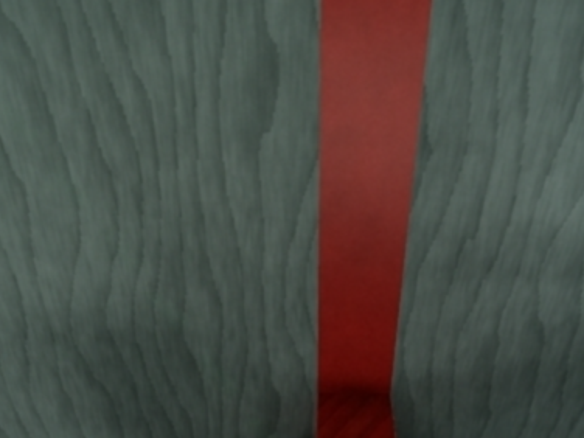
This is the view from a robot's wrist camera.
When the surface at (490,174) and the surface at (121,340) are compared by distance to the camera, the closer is the surface at (490,174).
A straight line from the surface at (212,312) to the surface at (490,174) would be 0.051 m long.
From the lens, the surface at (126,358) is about 0.101 m away.
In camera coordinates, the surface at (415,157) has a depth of 0.078 m.
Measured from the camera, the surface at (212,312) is 0.094 m away.
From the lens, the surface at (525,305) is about 0.089 m away.
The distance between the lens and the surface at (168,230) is 0.086 m.
